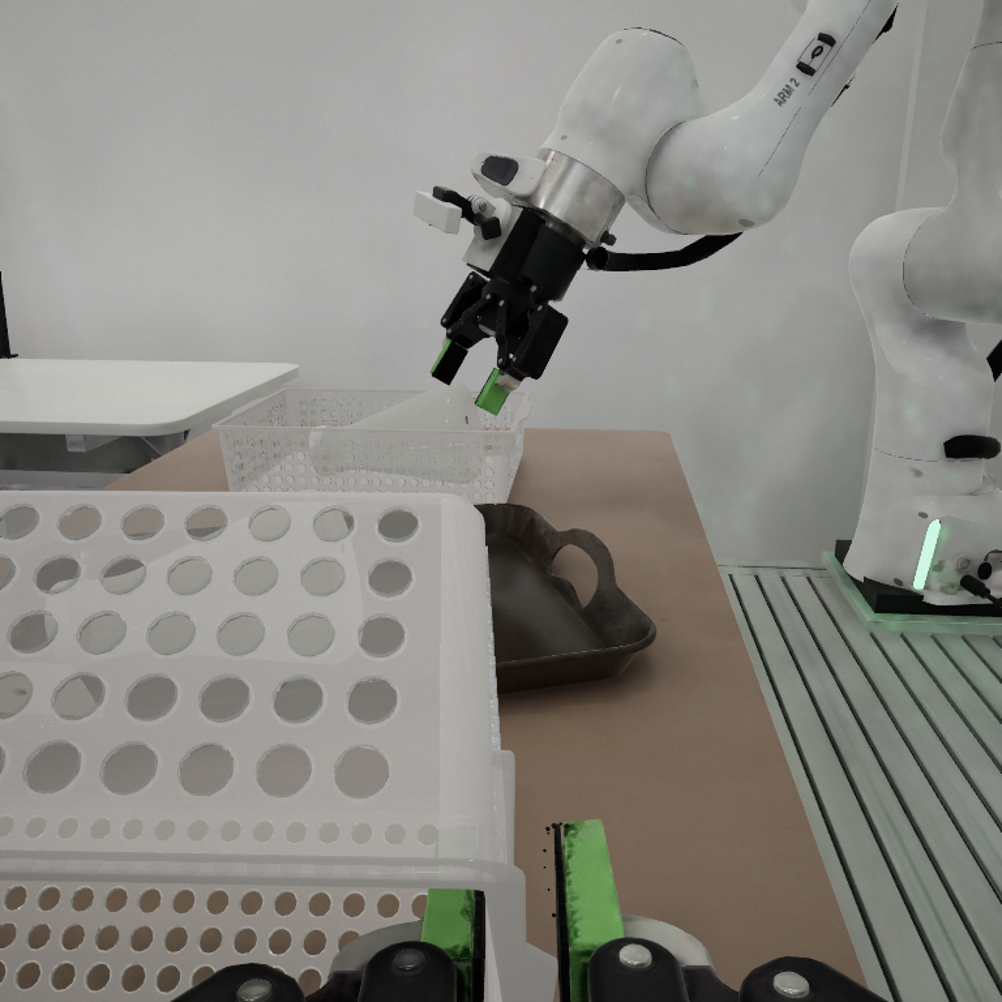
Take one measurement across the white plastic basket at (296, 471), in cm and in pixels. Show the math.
Real size ~ 28.8 cm
Edge pixels: (219, 442), (523, 448)
Apparent size = sqrt((523 - 219)**2 + (448 - 442)**2) = 304 px
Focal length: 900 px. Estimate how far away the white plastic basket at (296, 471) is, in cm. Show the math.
Depth = focal length * real size / apparent size = 900 * 28.8 / 304 = 85.3 cm
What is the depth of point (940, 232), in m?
0.859
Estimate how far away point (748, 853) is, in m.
0.386
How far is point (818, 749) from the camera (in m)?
0.722
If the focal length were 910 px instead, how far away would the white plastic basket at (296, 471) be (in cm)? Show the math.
Depth = focal length * real size / apparent size = 910 * 28.8 / 304 = 86.2 cm
